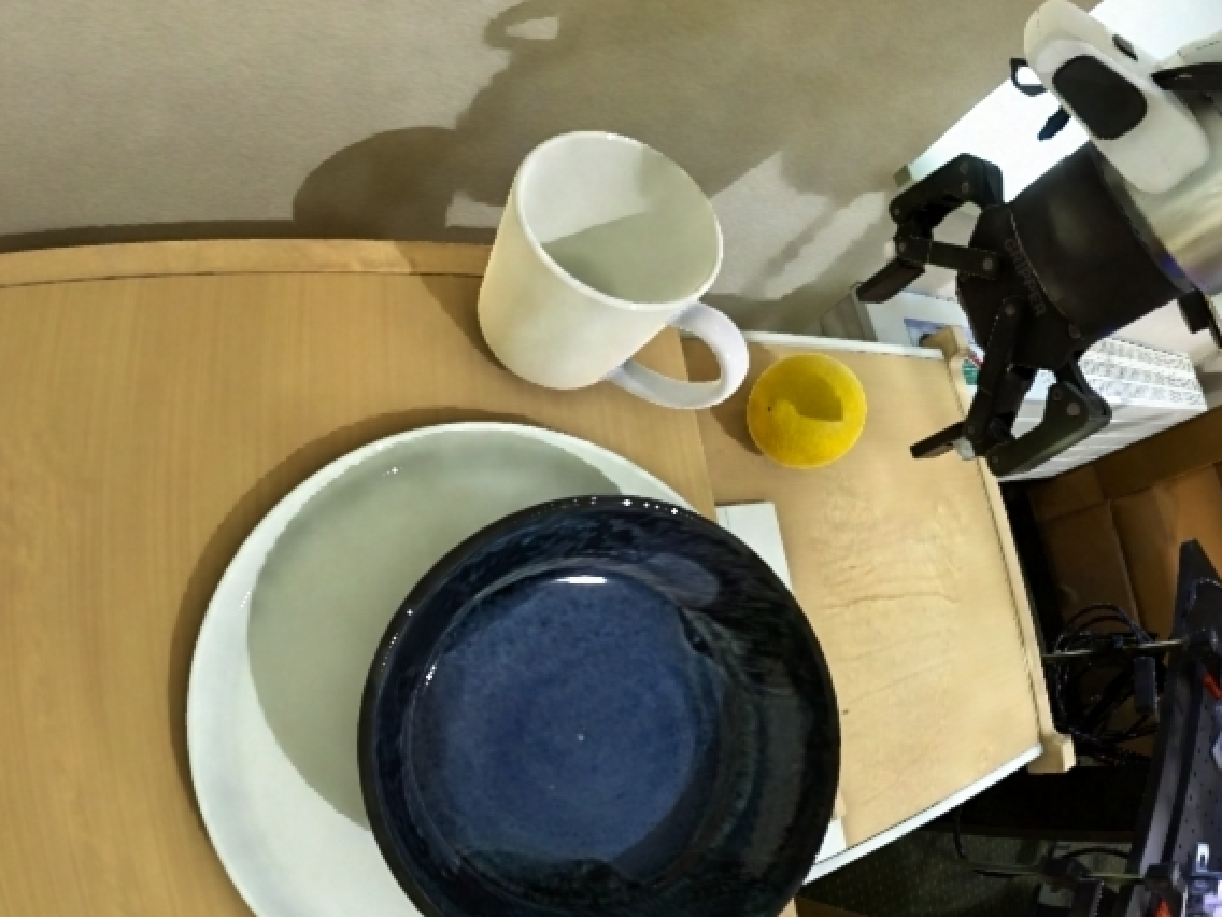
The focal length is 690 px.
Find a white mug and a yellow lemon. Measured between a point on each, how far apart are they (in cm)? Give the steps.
White mug: pixel (575, 265), depth ≈ 34.8 cm
Yellow lemon: pixel (822, 416), depth ≈ 38.2 cm
Offset across the image ≈ 15.5 cm
Depth offset = 38.2 − 34.8 = 3.4 cm
Total distance = √(offset across the image² + depth offset²) = √(15.5² + 3.4²) = 15.9 cm
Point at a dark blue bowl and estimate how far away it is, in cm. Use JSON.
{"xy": [620, 763], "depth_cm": 27.5}
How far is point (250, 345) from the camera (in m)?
0.268
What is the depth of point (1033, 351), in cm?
27.0
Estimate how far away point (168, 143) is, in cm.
29.4
